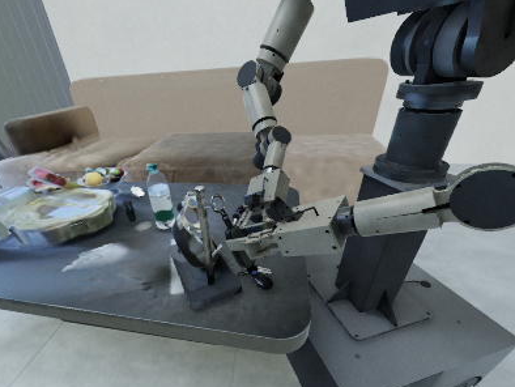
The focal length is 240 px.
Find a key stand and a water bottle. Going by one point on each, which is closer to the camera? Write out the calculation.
Key stand: at (204, 272), depth ≈ 62.9 cm
Water bottle: at (156, 182), depth ≈ 75.5 cm
Comparison: 62.9 < 75.5
Closer: key stand
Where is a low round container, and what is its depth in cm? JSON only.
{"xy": [43, 238], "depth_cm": 79.3}
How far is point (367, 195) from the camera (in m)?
0.594
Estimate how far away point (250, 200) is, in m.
0.487
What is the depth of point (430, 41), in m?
0.403
